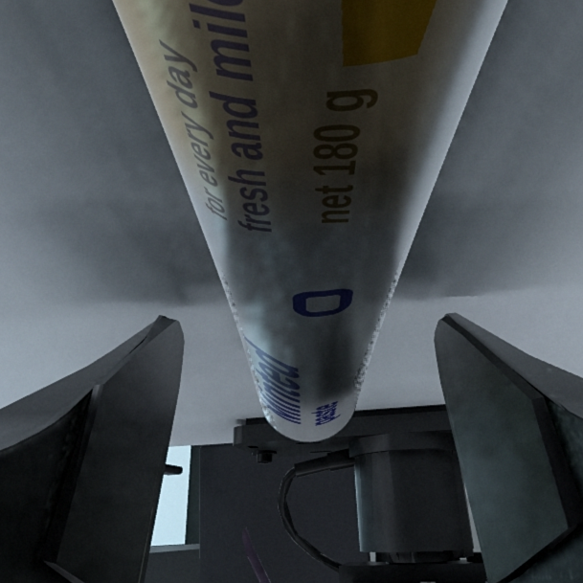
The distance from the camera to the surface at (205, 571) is 133.6 cm.
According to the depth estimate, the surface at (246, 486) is 135.6 cm from the camera.
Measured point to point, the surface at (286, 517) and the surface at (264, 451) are 4.1 cm apart.
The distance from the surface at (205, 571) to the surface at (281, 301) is 144.8 cm.
